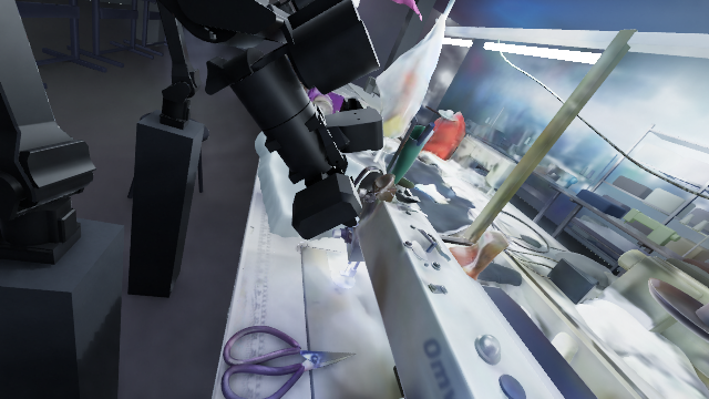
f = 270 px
The distance from the camera to the hanging white plastic bag at pixel (413, 75) is 98.0 cm.
The z-distance from the camera to the pole at pixel (503, 196) is 86.0 cm.
Of point (278, 57) and the purple handled scissors at pixel (258, 369), the more remote from the camera is the purple handled scissors at pixel (258, 369).
From the lens, point (106, 397) is about 62.2 cm away.
Between point (419, 48) and point (54, 385), the nearer to the camera turns out to be point (54, 385).
Along the camera's viewing axis, point (61, 396) is 45.5 cm out.
Depth comparison of point (295, 130) and point (131, 256): the farther is point (131, 256).
